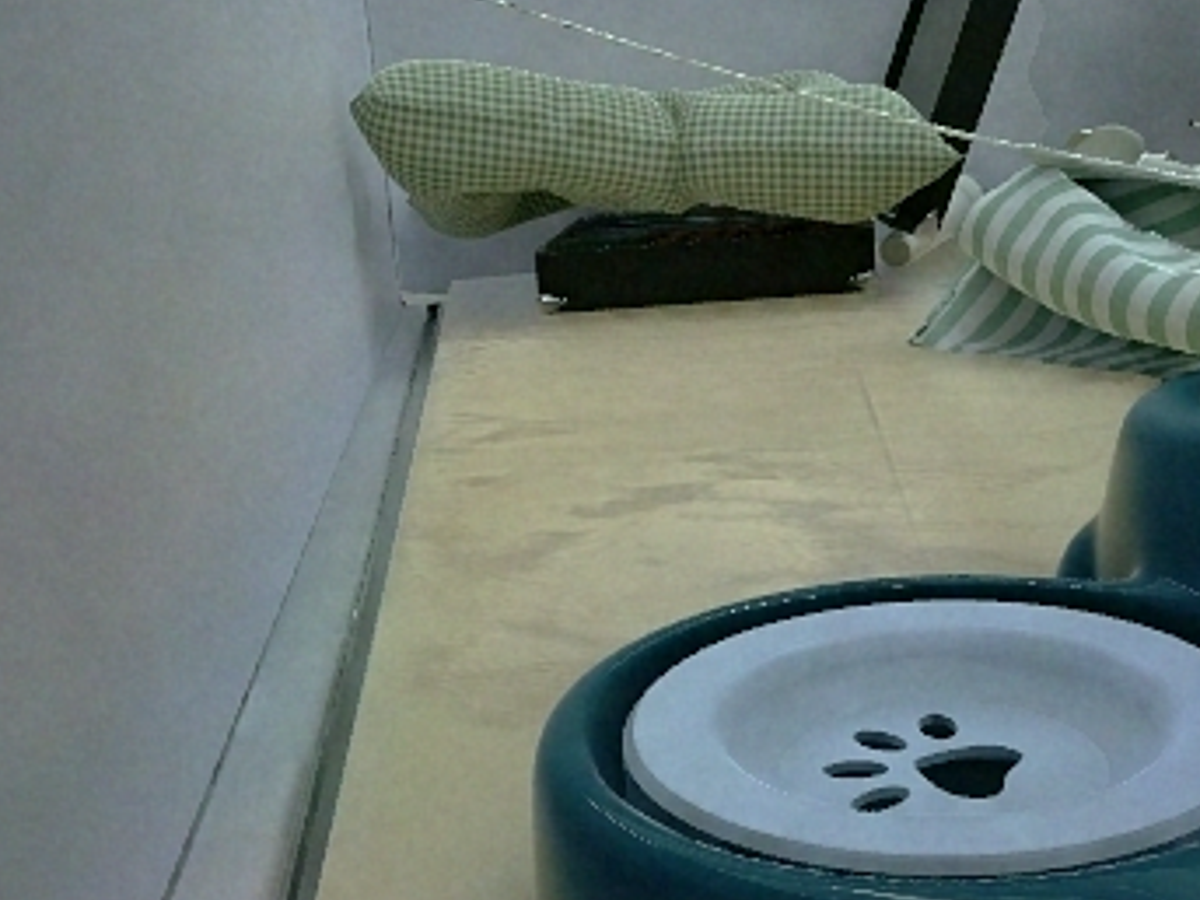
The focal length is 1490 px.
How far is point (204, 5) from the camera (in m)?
0.423
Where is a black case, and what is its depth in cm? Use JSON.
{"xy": [970, 29], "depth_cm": 84.6}
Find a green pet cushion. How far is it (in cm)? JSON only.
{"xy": [463, 183], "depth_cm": 82.5}
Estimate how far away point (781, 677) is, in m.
0.230
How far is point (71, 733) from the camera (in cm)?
23.2
